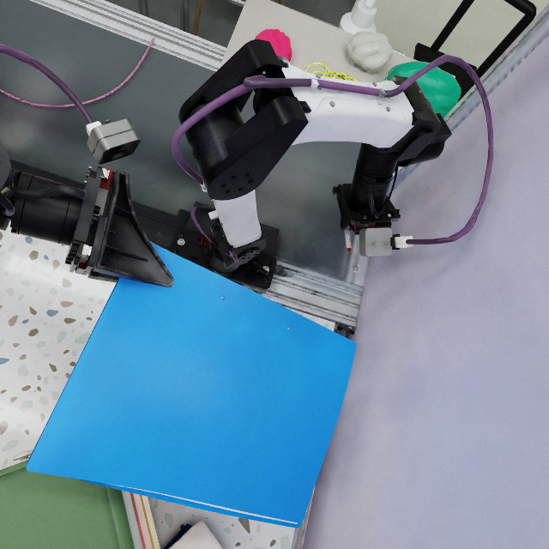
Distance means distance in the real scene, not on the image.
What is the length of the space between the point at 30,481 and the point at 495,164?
66.8 centimetres

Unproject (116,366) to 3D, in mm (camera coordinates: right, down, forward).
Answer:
(-154, 90, 376)

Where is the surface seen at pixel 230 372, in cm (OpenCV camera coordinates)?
(-4.9, 11.0, 43.1)

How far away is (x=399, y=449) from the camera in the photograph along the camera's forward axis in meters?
0.498

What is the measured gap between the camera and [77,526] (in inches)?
16.06

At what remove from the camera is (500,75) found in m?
0.549

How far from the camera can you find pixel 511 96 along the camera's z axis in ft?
1.713

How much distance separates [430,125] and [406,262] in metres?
0.257

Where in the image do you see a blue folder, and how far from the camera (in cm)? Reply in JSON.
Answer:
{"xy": [132, 402], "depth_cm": 37.9}

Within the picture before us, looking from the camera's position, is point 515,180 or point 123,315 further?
point 515,180

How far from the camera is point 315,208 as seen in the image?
0.855m

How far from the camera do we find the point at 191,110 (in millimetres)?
383

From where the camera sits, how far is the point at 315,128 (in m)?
0.381

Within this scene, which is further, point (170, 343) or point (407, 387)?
point (407, 387)

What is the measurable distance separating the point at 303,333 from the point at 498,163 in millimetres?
335

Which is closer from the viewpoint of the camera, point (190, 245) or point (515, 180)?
point (515, 180)

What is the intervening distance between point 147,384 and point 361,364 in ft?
1.402

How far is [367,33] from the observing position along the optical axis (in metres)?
1.013
